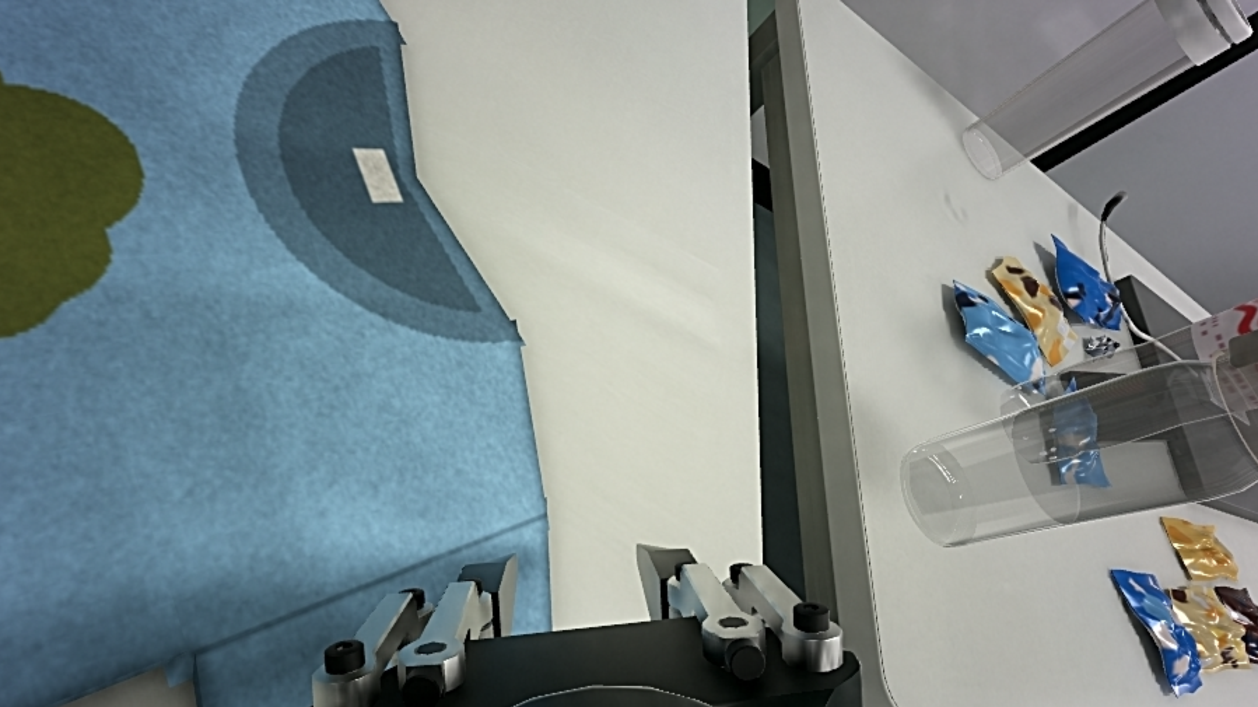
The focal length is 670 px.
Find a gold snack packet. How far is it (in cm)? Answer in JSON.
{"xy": [1051, 331], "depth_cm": 58.1}
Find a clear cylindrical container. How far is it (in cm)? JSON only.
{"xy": [1048, 105], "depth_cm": 57.8}
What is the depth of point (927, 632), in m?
0.361
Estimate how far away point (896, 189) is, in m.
0.526
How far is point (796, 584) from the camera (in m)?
1.371
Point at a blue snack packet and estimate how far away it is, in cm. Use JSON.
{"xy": [1023, 349], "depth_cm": 50.6}
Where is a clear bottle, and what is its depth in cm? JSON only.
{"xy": [1036, 468], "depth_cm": 32.7}
